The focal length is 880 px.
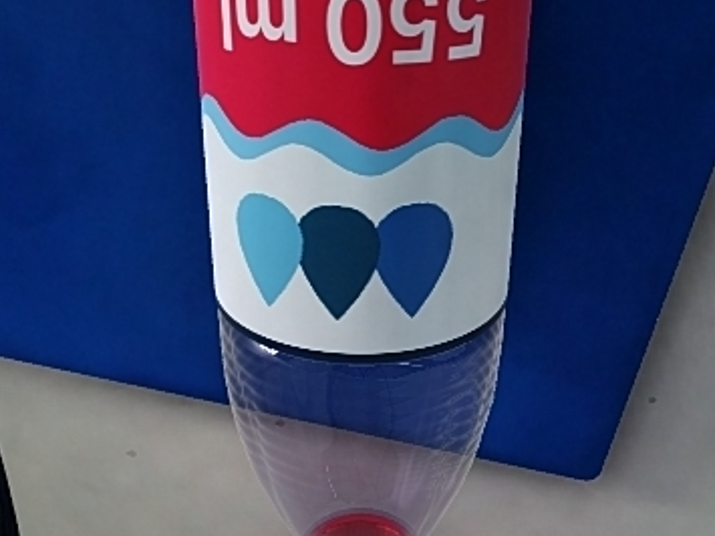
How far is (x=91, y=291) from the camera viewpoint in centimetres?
23.8

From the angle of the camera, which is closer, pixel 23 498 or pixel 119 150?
pixel 119 150

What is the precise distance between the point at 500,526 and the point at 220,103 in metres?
0.175

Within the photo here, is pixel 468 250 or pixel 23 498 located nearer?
pixel 468 250

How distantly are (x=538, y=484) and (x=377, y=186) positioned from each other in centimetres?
15.0

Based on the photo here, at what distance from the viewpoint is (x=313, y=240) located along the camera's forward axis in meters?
0.154

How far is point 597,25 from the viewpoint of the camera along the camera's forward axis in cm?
19.2

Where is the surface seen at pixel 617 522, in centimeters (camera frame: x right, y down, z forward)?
(7.9, 7.7, 26.8)

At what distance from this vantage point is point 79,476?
0.283 m

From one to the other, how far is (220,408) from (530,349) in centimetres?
9.6

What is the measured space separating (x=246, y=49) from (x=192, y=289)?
0.102 meters

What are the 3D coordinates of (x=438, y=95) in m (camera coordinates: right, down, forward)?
(0.013, -0.028, 0.143)

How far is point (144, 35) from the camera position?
0.671 ft

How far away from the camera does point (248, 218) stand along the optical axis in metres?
0.159

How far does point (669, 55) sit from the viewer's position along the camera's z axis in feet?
0.632

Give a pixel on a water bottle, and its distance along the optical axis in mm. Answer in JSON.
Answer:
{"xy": [343, 432], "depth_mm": 173}

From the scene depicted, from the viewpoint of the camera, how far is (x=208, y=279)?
0.232m

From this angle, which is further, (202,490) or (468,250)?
(202,490)
